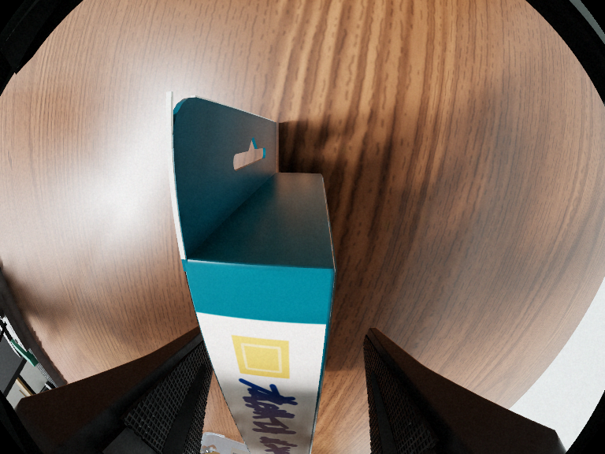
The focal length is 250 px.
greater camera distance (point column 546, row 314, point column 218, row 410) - Point column 218, row 410.
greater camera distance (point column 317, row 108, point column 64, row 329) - Point column 64, row 329.
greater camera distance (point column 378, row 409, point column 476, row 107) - Point column 476, row 107.
